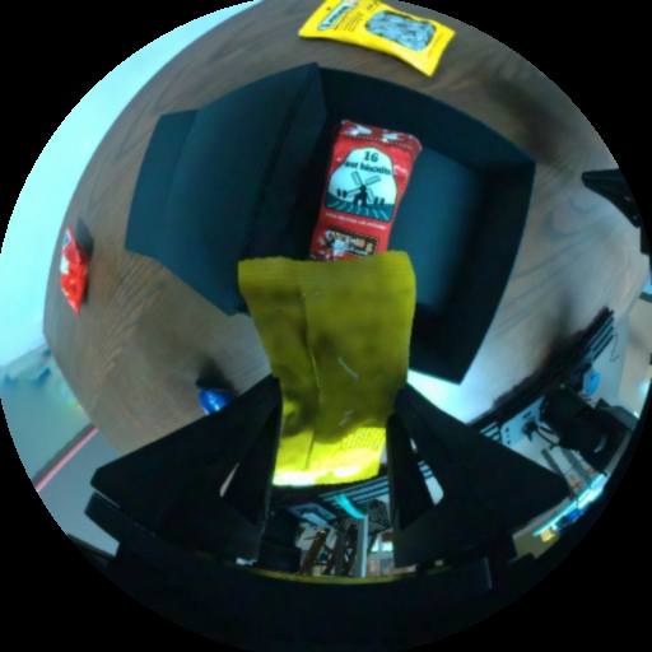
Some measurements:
- Depth reading at the red biscuit packet at (382, 162)?
- About 133 millimeters.
- Can you tell me whether the yellow snack wrapper at (322, 375) or the red snack bag at (71, 273) is closer to the camera?
- The yellow snack wrapper.
- How far does the camera sit from the point at (141, 250)?
- About 222 millimeters.
- Which is the more distant of the point at (516, 276) and the point at (276, 498)?
- The point at (276, 498).
- If I'm looking through this camera, how far away is the point at (403, 199)?
- About 182 millimeters.
- Report the depth value at the point at (353, 222).
- About 153 millimeters.
- The point at (447, 271) is how far from the camera?
- About 199 millimeters.
